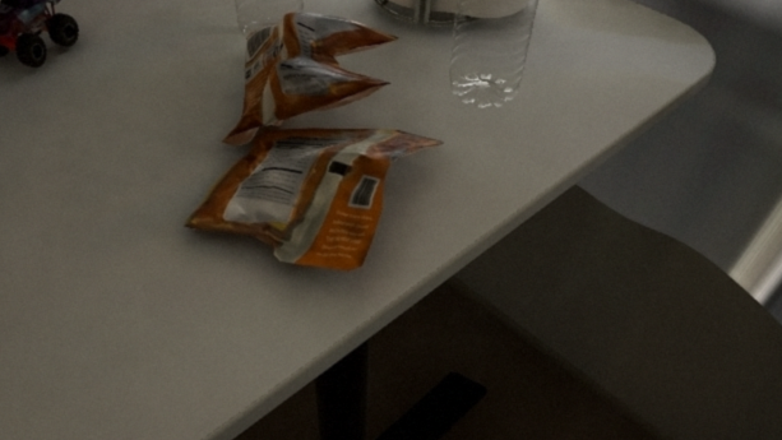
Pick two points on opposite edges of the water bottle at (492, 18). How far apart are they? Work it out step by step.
True size ≈ 6.0 cm
Endpoints: (455, 14), (533, 23)
Size in the image = √((533 − 455)² + (23 − 14)²) = 79 px
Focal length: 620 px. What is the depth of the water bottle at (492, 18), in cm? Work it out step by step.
Distance = focal length × true size ÷ size in the image = 620 × 6.0 ÷ 79 = 47.1 cm
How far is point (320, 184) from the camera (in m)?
0.41
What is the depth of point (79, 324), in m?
0.38
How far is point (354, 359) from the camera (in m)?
0.70
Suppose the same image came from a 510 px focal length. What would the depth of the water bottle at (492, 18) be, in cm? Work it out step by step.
Distance = focal length × true size ÷ size in the image = 510 × 6.0 ÷ 79 = 38.7 cm
